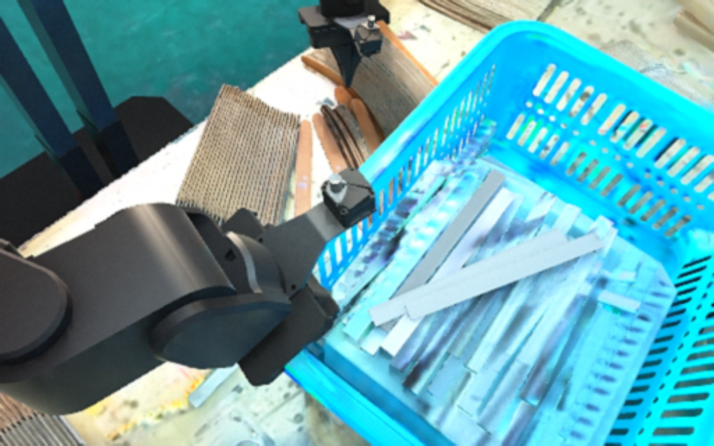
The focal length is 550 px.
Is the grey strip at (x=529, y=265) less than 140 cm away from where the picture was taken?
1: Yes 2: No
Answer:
1: Yes
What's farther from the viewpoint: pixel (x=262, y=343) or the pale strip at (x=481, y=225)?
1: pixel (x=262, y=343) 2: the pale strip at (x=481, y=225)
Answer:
2: the pale strip at (x=481, y=225)
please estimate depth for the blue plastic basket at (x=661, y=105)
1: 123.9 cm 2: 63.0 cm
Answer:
2: 63.0 cm
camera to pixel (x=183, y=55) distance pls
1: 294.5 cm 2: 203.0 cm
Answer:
2: 203.0 cm
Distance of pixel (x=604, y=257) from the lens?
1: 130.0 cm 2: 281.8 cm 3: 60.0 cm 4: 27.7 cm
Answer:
3: 60.0 cm
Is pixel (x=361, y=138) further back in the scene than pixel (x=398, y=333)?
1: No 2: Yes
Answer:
2: Yes
